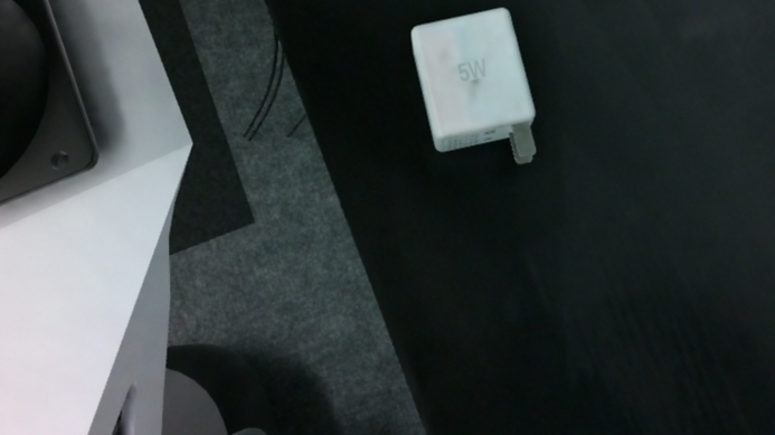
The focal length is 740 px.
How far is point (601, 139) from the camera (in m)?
0.330
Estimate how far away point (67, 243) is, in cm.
22.4
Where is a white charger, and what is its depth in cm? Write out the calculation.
Pixel: (475, 76)
Edges: (459, 16), (487, 141)
Size in pixels = sqrt((487 - 459)**2 + (141 - 16)**2) = 128 px
Real size ~ 5.5 cm
Depth = focal length * real size / size in pixels = 740 * 5.5 / 128 = 31.8 cm
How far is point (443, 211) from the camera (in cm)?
32.5
